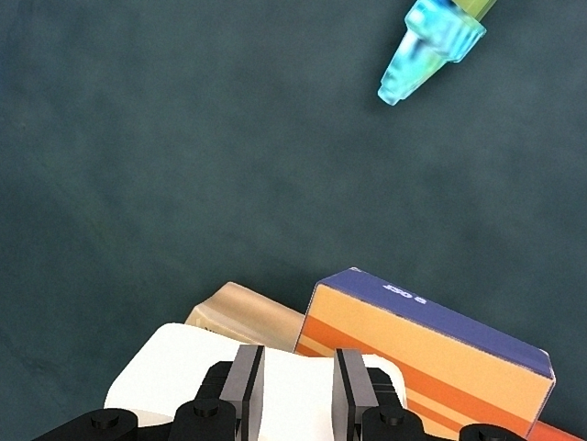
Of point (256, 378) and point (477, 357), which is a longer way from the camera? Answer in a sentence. My answer is point (477, 357).
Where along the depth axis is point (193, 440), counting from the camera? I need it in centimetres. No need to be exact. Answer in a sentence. That's 10 centimetres.
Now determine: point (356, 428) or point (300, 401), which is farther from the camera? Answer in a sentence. Point (300, 401) is deeper.
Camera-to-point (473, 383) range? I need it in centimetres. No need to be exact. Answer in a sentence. That's 20 centimetres.
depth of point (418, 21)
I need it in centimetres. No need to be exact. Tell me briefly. 23 centimetres from the camera.
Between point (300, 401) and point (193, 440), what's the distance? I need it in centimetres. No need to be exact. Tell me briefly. Approximately 7 centimetres.
